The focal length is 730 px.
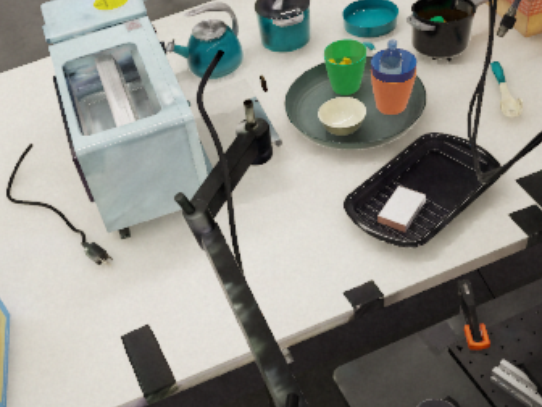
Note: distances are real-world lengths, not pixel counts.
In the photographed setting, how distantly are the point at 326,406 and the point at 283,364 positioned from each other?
135.3 cm

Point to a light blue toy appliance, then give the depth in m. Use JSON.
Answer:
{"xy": [99, 41], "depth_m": 1.241}

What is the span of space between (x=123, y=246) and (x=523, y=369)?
627 millimetres

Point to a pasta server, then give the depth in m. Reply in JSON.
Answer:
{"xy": [518, 107], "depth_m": 1.297}

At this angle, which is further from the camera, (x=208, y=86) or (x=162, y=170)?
(x=208, y=86)

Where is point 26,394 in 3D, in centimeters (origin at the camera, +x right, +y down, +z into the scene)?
(-34.7, 27.1, 99.8)

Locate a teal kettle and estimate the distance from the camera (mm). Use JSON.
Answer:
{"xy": [228, 63], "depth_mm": 1452}

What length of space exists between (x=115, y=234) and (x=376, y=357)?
0.471 metres

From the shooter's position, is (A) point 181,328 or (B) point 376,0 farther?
(B) point 376,0

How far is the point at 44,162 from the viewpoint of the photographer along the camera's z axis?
1.347 m

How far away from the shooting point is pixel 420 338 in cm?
105.1

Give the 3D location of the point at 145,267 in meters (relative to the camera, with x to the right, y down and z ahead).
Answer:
(-0.199, 0.101, 1.141)

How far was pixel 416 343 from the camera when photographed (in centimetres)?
104.6

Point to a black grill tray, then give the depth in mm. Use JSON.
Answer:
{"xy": [452, 193], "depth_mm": 1181}

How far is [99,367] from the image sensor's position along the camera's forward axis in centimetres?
101.9

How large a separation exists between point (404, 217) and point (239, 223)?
261 mm

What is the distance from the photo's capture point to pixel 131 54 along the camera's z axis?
4.092ft

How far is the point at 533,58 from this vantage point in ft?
4.590

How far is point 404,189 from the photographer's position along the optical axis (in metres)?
1.174

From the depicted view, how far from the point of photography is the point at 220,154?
61.5 centimetres

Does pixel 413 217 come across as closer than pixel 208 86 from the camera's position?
Yes
